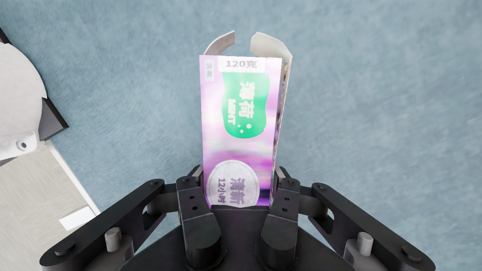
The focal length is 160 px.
Q: How far must the end effector move forward until its tips are level with the spot at pixel 2,101? Reply in plain English.
A: Roughly 5.5 centimetres.
Q: Before approaching the spot at pixel 51,134, how far must I move horizontally and vertically to be lined up? Reply in plain English.
A: Jog 27.3 centimetres left and 1.7 centimetres up.
Q: How much must you move, and which ways, to put your fingers on the spot at pixel 10,123? Reply in plain English.
A: The spot at pixel 10,123 is 29.0 centimetres left, 3.8 centimetres up and 6.1 centimetres forward.
Q: Which way in the onboard image, up or down, gets the tool pointing at the spot at pixel 2,101? Reply in plain English.
A: Up, in its own frame.
Q: Measure the sideways offset of the spot at pixel 2,101 from the jaws. Reply in plain English.
A: 28.3 centimetres left.
Q: How far must you still advance to be level with the spot at pixel 51,134? Reply in plain English.
A: Around 8.8 centimetres to go.
